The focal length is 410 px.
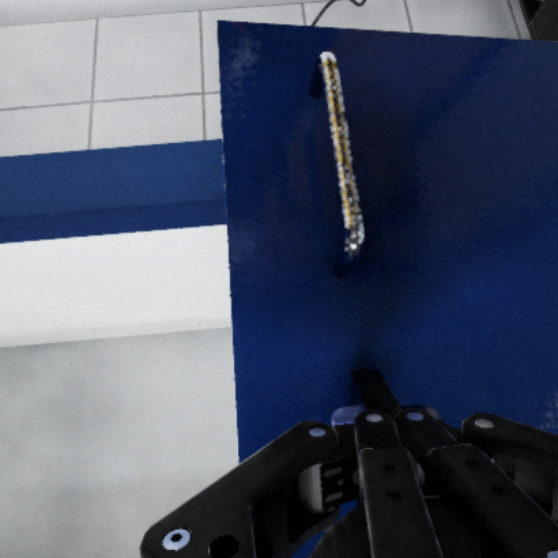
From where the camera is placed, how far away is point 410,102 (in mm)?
228

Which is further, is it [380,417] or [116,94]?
[116,94]

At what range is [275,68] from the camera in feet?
0.735

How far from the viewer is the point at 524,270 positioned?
20.1cm

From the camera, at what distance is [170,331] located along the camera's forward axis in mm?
595

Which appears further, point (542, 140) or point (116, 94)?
point (116, 94)

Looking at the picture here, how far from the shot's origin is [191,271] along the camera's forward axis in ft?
1.224

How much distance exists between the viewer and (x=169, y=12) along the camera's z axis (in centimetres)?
82.4

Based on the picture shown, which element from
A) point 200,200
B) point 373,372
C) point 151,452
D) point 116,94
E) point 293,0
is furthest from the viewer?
point 293,0

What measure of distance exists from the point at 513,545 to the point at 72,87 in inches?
35.81

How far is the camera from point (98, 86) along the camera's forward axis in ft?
2.525

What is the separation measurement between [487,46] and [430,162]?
99mm

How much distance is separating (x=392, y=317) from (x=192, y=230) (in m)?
0.168

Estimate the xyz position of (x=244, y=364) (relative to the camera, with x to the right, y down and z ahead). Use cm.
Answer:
(-1.4, 3.6, 16.9)

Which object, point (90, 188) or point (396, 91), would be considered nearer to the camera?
point (396, 91)

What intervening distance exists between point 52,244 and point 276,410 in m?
0.225

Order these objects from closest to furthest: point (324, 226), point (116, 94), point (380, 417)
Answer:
1. point (380, 417)
2. point (324, 226)
3. point (116, 94)

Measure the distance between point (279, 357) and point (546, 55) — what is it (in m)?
0.252

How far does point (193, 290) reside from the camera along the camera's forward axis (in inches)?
16.75

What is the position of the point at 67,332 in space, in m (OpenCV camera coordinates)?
(-0.284, 0.073, 0.551)

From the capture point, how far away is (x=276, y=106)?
21.6 centimetres

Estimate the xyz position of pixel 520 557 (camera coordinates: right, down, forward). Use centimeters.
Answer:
(4.1, 4.7, 6.6)
